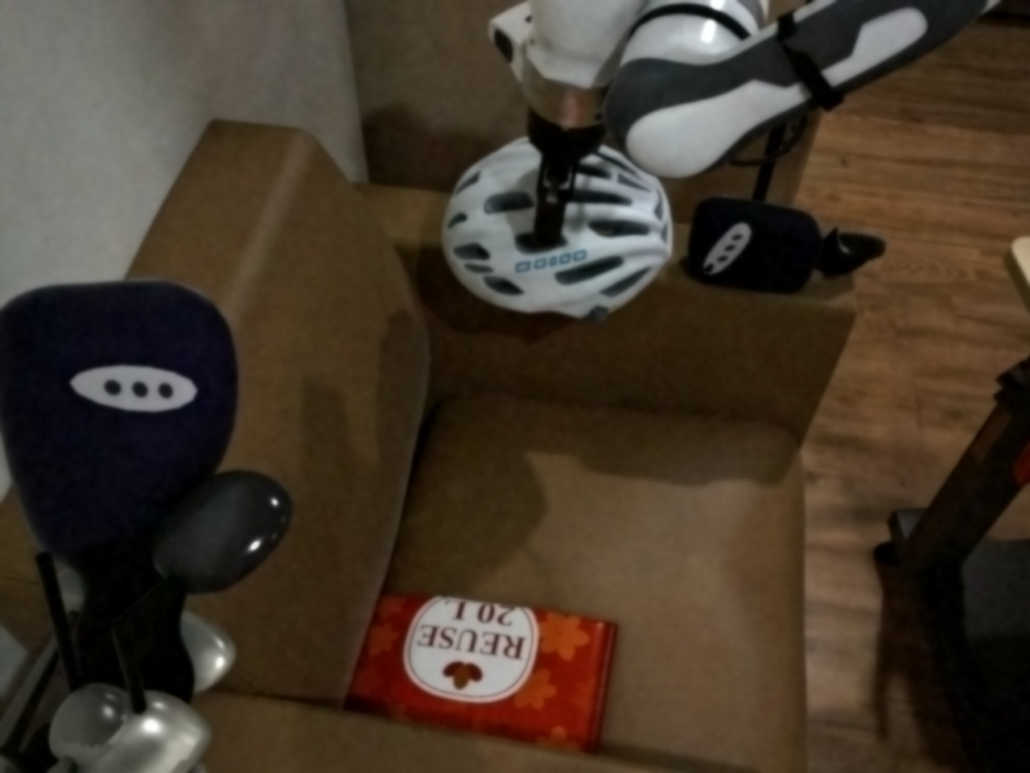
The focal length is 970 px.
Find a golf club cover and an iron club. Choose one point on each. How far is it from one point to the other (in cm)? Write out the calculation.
Golf club cover: pixel (751, 247), depth: about 108.9 cm
Iron club: pixel (92, 721), depth: about 60.7 cm
Difference across the image: about 64.2 cm
Depth difference = 108.9 - 60.7 = 48.2 cm
Distance = sqrt(difference across the image^2 + depth difference^2) = sqrt(64.2^2 + 48.2^2) = 80.3 cm
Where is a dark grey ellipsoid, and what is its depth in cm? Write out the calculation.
Position in the image: (195, 539)
Opposite edges: (119, 657), (266, 474)
Apparent size = sqrt((266 - 119)^2 + (657 - 474)^2) = 235 px
True size: about 13.6 cm
Distance = focal length * true size / apparent size = 970 * 13.6 / 235 = 56.1 cm
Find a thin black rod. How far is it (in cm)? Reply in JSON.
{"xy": [46, 560], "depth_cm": 54.8}
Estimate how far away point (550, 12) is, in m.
0.71
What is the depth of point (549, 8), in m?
0.71
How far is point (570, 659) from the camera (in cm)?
107.2
